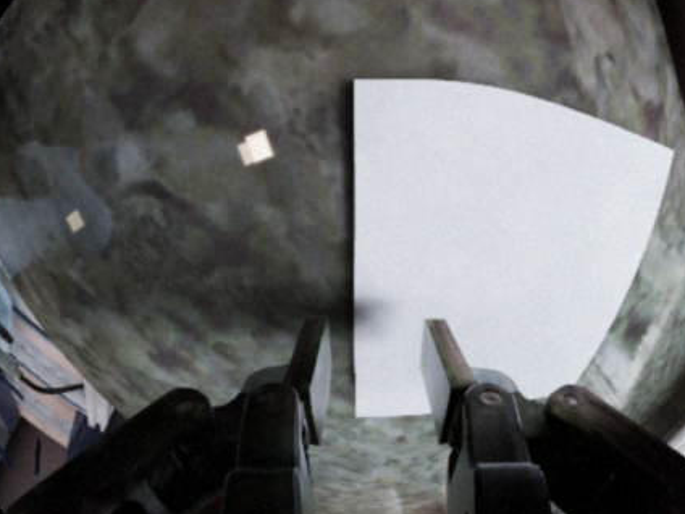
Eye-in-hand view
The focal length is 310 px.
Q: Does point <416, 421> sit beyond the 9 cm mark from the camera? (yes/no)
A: Yes.
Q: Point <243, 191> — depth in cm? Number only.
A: 9.2
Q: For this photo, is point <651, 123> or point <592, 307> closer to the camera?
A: point <651, 123>
